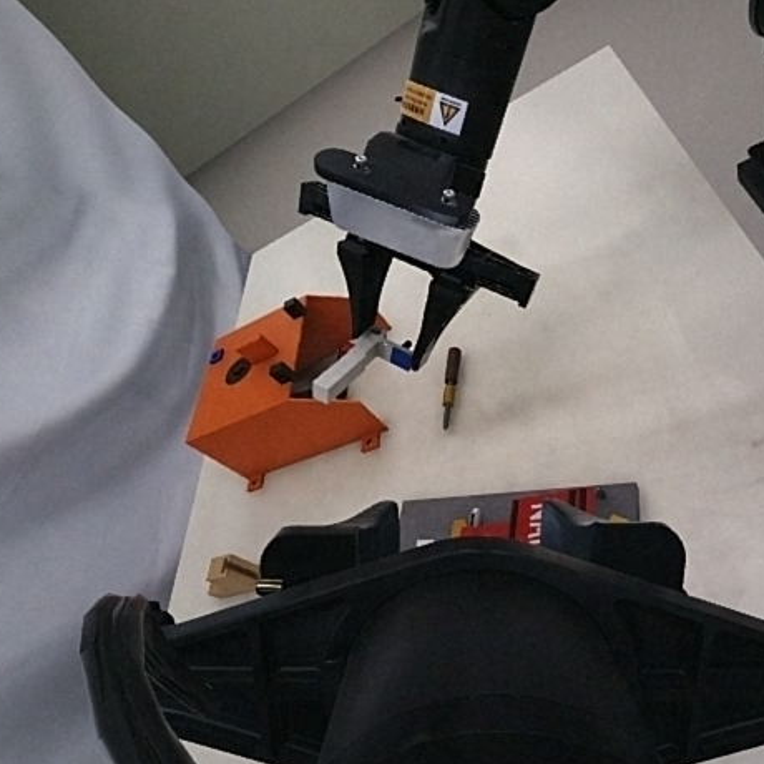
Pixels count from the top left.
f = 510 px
Determine if the contact block located at <243, 578> is positioned left of the end effector. Yes or no?
=> Yes
What is the current distance between the fingertips and the spot at <761, 432>?
=> 295 mm
How far is the contact block located at <243, 578> in front of your fingers, counting only the direction they point?
=> 291 mm
